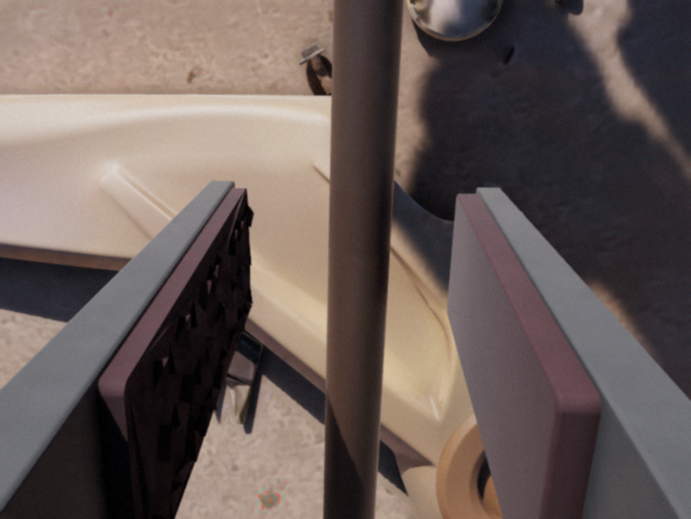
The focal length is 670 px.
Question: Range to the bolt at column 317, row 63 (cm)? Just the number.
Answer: 32.7

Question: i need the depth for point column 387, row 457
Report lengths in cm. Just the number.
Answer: 35.0

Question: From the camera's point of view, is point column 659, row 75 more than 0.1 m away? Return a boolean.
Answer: true

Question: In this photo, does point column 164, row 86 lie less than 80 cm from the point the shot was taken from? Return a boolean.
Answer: true

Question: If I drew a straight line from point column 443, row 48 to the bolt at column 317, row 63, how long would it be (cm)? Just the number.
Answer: 6.3

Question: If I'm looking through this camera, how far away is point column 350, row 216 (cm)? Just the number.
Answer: 8.7

